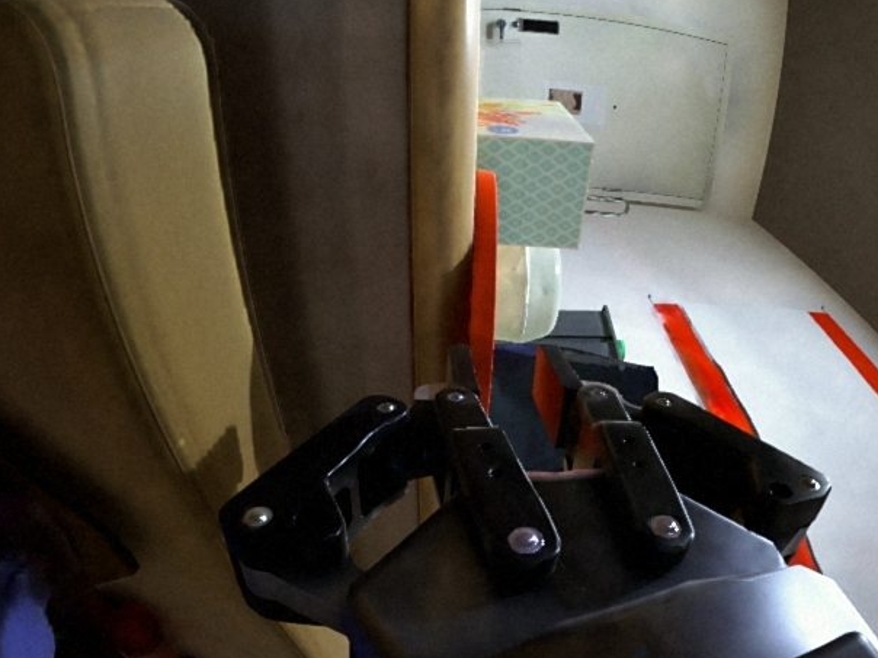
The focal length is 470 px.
what in-plane offset gets the end effector aligned with the spot at pixel (295, 82) in the wrist cam view
I need it in centimeters. Format: JSON Count right and up as positive. Answer: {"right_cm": -7.6, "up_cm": 10.6}
what in-plane offset gets the end effector aligned with the spot at pixel (285, 448) in the wrist cam view
I need it in centimeters. Format: JSON Count right and up as positive. Answer: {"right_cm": -9.3, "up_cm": -5.0}
Can you tell how far the spot at pixel (295, 82) is from the camera? I need it in centimeters. Format: JSON Answer: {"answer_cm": 15.6}
Robot, how far forward along the approach axis is the spot at pixel (285, 448) from your fingertips? I need it in centimeters. Format: JSON Answer: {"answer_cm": 2.0}
